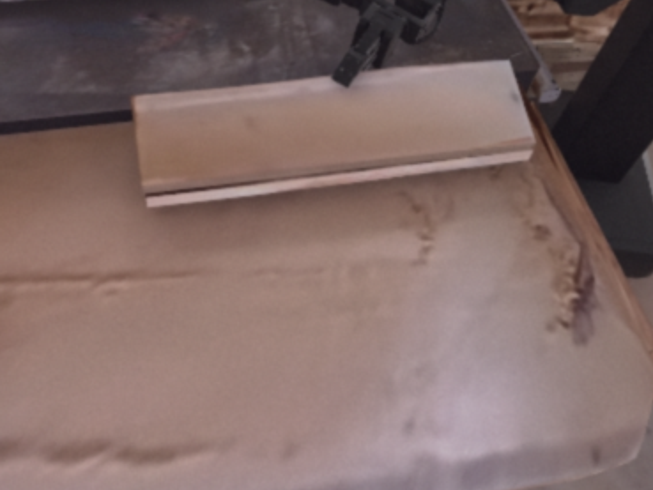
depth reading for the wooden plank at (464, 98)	91.3 cm.
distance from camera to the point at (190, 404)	70.9 cm.
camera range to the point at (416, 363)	76.6 cm.
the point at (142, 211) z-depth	84.6 cm.
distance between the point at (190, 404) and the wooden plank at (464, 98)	54.9 cm.
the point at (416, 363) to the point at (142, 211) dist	40.2 cm.
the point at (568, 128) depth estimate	172.4 cm.
